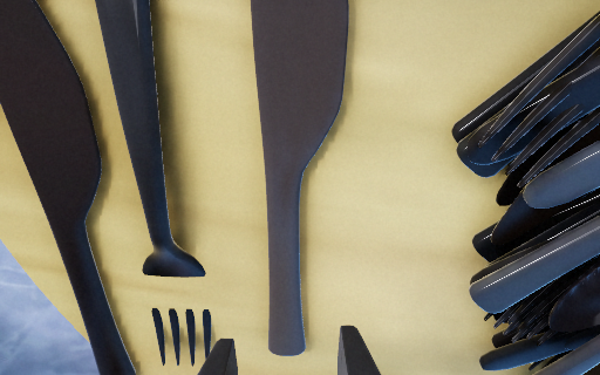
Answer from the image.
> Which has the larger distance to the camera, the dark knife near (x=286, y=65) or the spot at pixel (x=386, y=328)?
The spot at pixel (x=386, y=328)
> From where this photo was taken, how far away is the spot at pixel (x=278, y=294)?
0.153 metres
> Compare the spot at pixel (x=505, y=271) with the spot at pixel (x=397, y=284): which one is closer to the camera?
The spot at pixel (x=505, y=271)
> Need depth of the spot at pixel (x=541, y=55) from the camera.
0.109 metres
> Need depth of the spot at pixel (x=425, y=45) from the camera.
0.108 metres
